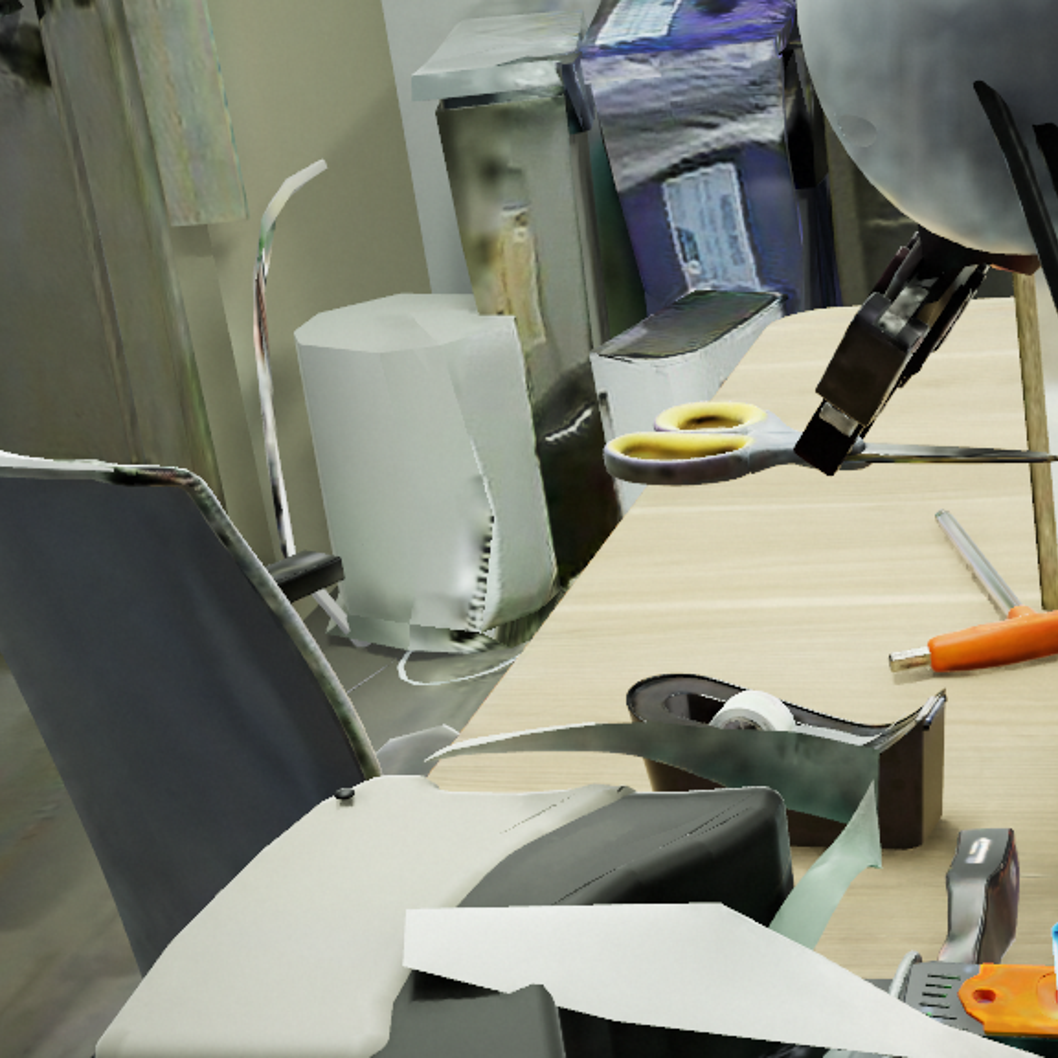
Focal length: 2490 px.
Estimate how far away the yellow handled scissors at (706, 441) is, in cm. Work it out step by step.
Real size ≈ 8.7 cm
Opposite edges: (604, 457), (795, 429)
Apparent size = sqrt((795 - 604)^2 + (457 - 429)^2) = 193 px
Depth = focal length * real size / apparent size = 2490 * 8.7 / 193 = 112.2 cm
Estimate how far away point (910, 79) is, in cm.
45.8
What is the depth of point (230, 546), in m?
1.25
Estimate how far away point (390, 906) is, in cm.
65.1
